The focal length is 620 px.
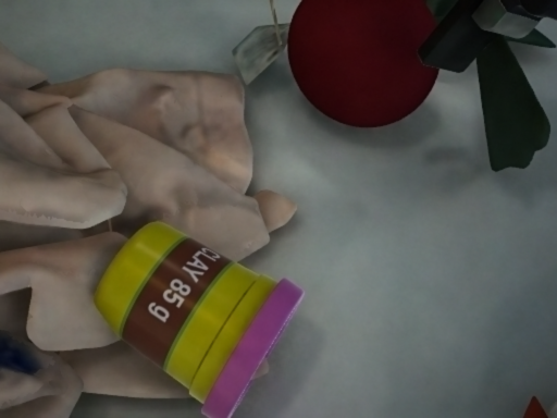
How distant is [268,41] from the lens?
31.9 cm

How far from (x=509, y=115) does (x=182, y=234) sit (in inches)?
6.13

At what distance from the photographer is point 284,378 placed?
0.228 meters

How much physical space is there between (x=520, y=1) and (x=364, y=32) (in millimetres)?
77

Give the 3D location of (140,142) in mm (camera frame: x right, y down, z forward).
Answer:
(-55, -27, 249)

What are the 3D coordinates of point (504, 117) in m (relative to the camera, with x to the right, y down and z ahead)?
(0.101, -0.041, 0.278)

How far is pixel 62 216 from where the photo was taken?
0.613 feet

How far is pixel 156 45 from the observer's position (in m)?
0.339

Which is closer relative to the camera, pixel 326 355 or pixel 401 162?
pixel 326 355

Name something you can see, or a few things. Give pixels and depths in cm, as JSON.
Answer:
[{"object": "yellow container", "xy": [211, 305], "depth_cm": 18.6}]

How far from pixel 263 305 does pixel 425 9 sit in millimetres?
162

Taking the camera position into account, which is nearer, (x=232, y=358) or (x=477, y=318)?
(x=232, y=358)

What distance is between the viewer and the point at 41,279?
0.184m

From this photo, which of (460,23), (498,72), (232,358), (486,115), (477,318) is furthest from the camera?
(486,115)

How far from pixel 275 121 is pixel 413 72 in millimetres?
76

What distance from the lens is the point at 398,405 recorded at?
0.745 ft

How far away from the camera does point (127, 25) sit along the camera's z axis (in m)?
0.347

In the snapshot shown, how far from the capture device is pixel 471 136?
324mm
